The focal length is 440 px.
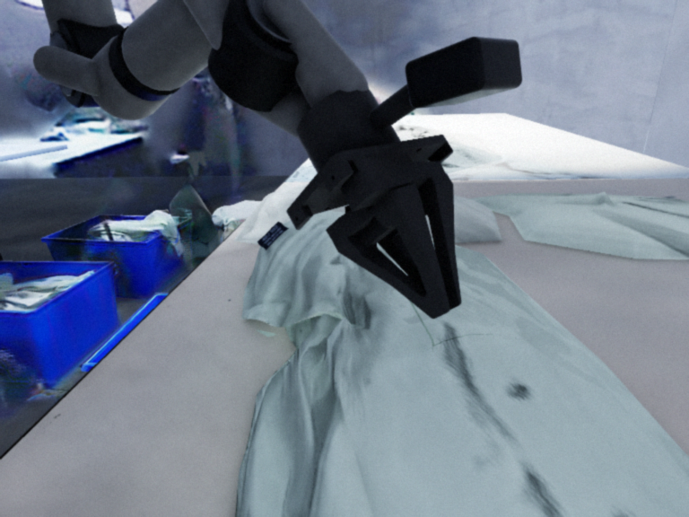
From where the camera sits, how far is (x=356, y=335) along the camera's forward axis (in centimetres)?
34.5

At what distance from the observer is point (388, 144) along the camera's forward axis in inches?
10.08

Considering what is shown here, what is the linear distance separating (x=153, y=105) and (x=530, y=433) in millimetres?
432

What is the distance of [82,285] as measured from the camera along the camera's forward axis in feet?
5.559

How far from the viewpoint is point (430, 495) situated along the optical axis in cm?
24.6

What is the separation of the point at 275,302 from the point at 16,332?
147.4 cm

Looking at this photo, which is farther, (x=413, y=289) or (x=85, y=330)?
(x=85, y=330)

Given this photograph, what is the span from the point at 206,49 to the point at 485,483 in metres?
0.350

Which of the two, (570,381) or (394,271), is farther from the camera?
(570,381)

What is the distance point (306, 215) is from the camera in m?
0.262

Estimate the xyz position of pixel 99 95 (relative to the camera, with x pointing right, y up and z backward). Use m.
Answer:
(-0.239, 0.159, -0.431)

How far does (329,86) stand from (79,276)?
6.348 feet

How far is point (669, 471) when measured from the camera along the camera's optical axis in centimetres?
26.3

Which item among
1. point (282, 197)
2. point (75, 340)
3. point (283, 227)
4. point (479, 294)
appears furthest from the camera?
point (75, 340)

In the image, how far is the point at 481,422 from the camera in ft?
0.911

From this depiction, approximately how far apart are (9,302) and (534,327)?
6.517ft

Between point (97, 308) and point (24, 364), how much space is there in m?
0.313

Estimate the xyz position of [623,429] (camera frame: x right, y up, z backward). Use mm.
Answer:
(179, -110, -284)

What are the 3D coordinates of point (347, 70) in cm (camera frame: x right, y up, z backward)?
(0.2, 11.3, -26.6)

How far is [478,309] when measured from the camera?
0.381 m

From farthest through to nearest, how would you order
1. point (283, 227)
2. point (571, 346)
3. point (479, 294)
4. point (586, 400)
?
point (283, 227)
point (479, 294)
point (571, 346)
point (586, 400)

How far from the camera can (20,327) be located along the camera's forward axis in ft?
5.000

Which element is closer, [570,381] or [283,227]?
[570,381]
